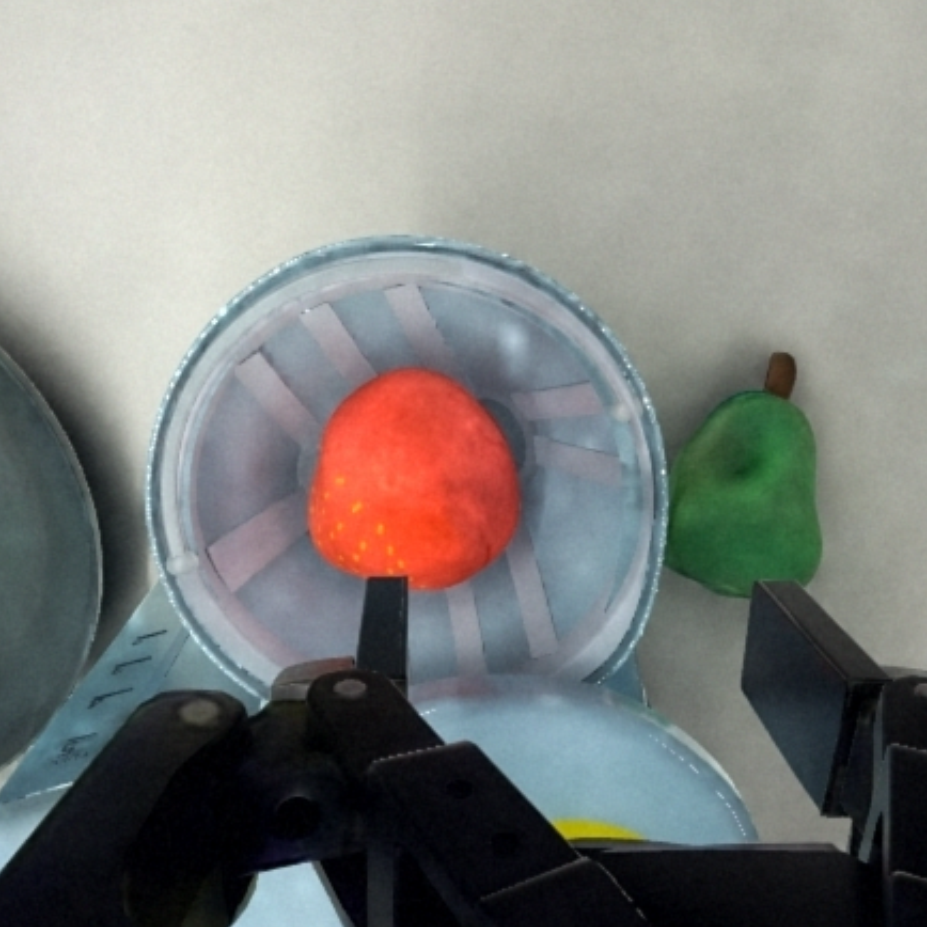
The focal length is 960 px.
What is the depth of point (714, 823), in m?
0.218
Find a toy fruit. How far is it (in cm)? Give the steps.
Position in the image: (428, 464)
Edges: (320, 457), (520, 501)
Apparent size = sqrt((520 - 320)^2 + (501 - 457)^2) = 205 px
Actual size ≈ 4.7 cm
Depth = focal length * actual size / apparent size = 960 * 4.7 / 205 = 22.0 cm
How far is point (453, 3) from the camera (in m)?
0.351
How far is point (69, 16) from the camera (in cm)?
35.6
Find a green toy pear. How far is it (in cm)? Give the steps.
Position in the image: (712, 539)
Edges: (742, 393), (742, 598)
Apparent size = 598 - 393 = 205 px
Actual size ≈ 7.8 cm
Depth = focal length * actual size / apparent size = 960 * 7.8 / 205 = 36.5 cm
